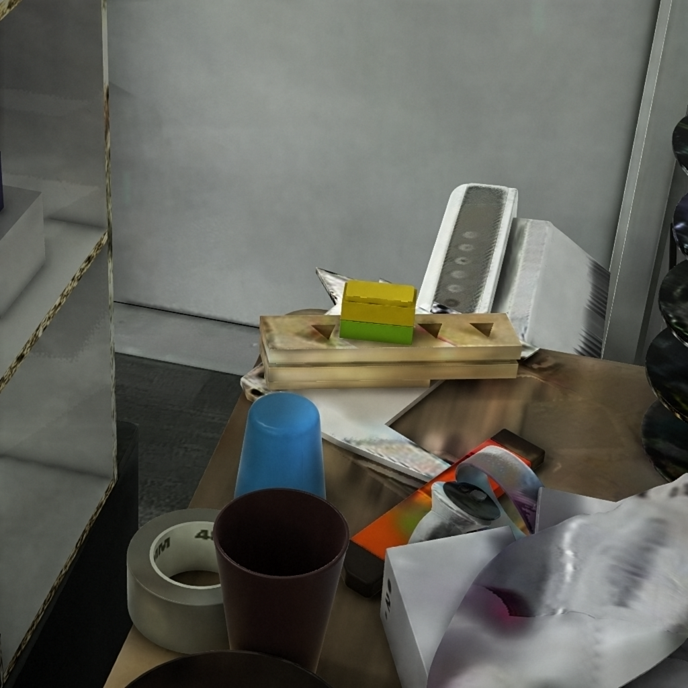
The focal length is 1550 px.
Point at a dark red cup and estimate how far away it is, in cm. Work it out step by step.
Position in the image: (283, 598)
Opposite edges: (216, 558), (336, 588)
Apparent span = √((336 − 216)² + (588 − 558)²) = 124 px
Real span ≈ 8.3 cm
Distance = focal length × real span ÷ apparent span = 1550 × 8.3 ÷ 124 = 103.8 cm
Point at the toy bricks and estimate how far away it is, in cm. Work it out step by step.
Position in the image: (361, 306)
Opposite edges: (341, 299), (415, 306)
Apparent span = √((415 − 341)² + (306 − 299)²) = 74 px
Real span ≈ 6.4 cm
Distance = focal length × real span ÷ apparent span = 1550 × 6.4 ÷ 74 = 134.1 cm
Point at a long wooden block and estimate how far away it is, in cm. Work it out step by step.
Position in the image: (291, 361)
Opposite edges: (260, 352), (522, 349)
Apparent span = √((522 − 260)² + (352 − 349)²) = 262 px
Real span ≈ 23.2 cm
Distance = focal length × real span ÷ apparent span = 1550 × 23.2 ÷ 262 = 137.3 cm
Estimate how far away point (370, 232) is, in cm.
257.0
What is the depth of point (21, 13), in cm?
133.9
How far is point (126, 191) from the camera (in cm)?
263.5
